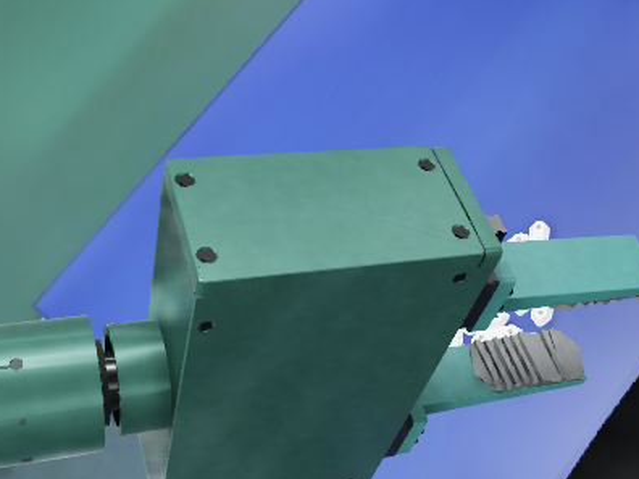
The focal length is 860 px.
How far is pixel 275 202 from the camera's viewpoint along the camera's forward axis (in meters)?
0.233

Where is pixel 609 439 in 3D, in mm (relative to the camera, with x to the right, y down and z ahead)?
(290, 201, 855)

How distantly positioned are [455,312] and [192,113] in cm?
54.1

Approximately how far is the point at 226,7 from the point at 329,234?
0.633m

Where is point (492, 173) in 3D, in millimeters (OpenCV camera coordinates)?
(124, -47, 625)

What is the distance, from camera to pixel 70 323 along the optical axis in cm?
26.0

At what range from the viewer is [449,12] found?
0.718 meters

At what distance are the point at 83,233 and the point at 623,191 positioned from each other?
1.412 feet

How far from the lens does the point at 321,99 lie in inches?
27.96

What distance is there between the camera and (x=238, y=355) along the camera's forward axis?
24.0cm

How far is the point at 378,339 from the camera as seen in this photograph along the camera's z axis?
0.842 feet

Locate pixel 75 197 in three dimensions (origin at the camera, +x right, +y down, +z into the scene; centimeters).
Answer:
(-21.4, -3.6, 75.5)

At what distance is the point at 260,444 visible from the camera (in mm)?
288

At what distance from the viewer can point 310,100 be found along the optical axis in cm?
71.3

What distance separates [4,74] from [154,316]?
0.686 metres

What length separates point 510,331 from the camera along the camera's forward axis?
1.821 feet

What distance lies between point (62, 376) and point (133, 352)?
0.023 meters

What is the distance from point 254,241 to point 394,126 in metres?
0.468
